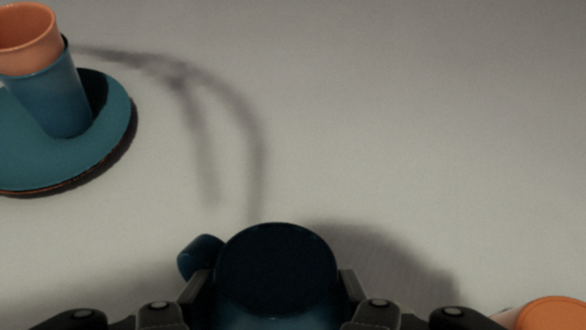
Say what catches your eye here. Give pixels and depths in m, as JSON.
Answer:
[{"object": "blue cup", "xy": [65, 100], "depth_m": 0.249}]

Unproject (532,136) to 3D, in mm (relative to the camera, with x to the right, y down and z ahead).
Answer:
(149, -18, 279)

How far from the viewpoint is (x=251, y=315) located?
0.469 ft

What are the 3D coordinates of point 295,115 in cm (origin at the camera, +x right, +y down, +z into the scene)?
(0.1, -3.2, 29.1)

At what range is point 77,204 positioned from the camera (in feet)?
0.818

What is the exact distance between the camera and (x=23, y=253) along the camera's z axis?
9.11 inches

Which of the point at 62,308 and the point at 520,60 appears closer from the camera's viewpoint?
the point at 62,308

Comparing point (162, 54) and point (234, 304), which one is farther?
point (162, 54)

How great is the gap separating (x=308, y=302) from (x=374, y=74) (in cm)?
20.5

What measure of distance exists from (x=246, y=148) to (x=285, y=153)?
0.024 metres

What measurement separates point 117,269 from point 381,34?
0.247m

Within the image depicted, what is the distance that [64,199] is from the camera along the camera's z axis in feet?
0.826

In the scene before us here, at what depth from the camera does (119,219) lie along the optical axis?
9.59 inches

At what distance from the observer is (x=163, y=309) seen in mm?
122

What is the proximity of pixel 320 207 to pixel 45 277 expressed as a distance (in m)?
0.144

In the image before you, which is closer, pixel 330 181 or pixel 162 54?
pixel 330 181

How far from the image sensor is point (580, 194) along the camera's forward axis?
0.827 feet

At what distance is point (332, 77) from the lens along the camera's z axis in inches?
12.30
